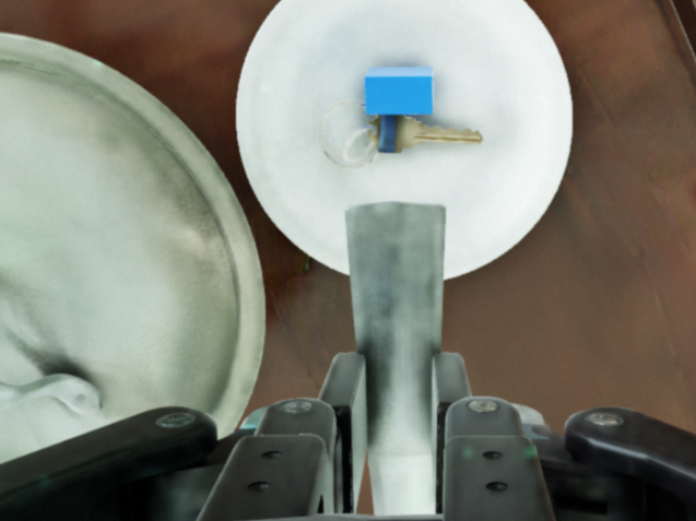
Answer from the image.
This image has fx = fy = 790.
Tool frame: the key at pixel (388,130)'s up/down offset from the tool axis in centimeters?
5.9 cm up.
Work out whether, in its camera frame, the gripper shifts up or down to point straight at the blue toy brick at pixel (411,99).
Up.
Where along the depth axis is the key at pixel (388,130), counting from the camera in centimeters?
34.5 cm.
